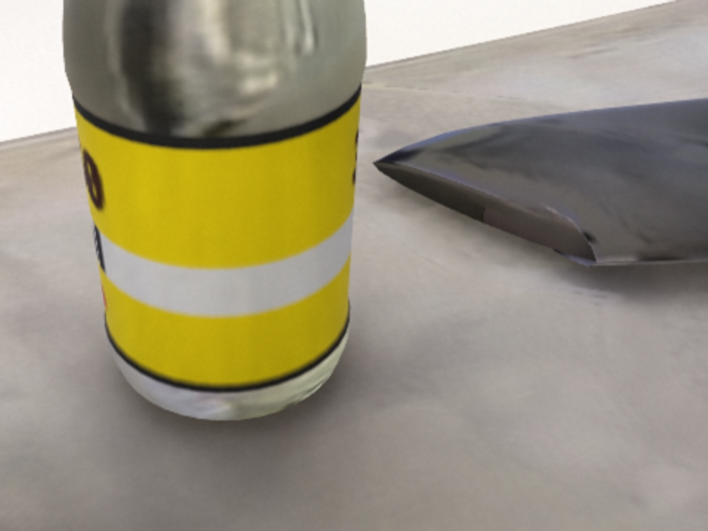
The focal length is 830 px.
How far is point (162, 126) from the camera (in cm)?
17.2
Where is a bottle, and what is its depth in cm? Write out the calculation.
Pixel: (195, 310)
Opposite edges: (90, 210), (353, 210)
Size in pixels = 353 - 90 = 263 px
Actual size ≈ 6.4 cm
Distance from the camera = focal length · actual size / size in pixels = 830 · 6.4 / 263 = 20.2 cm
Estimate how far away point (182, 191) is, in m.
0.181
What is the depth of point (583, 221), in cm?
26.9
